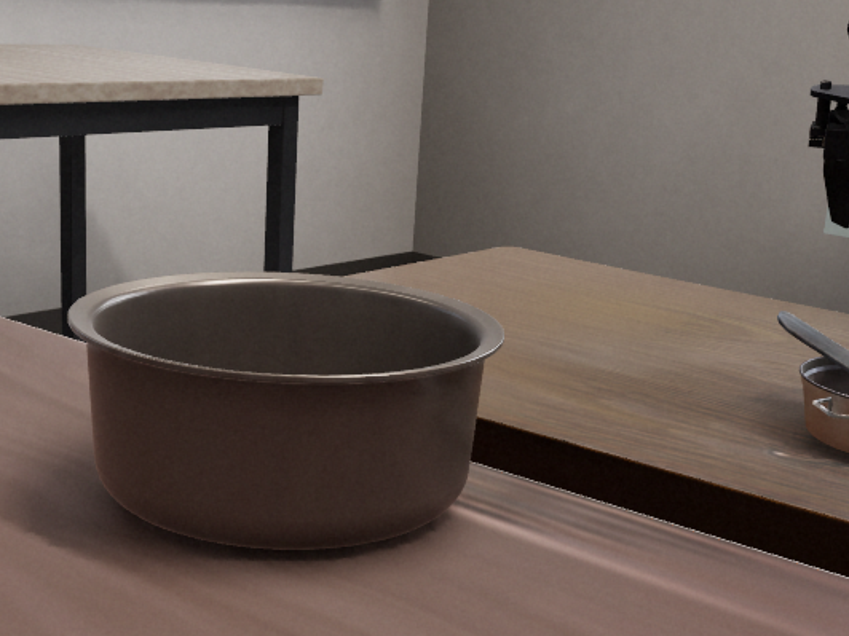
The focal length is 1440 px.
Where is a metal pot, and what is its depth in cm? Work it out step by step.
Pixel: (213, 404)
Edges: (91, 404), (476, 418)
Span in pixels = √((476 − 91)² + (418 − 404)²) = 385 px
Actual span ≈ 11.0 cm
Depth = focal length × actual span / span in pixels = 1440 × 11.0 / 385 = 41.1 cm
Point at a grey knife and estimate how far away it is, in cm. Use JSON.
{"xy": [805, 332], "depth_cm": 73.5}
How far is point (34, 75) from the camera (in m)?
2.26
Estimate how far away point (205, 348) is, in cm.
48.2
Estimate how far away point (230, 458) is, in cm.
38.5
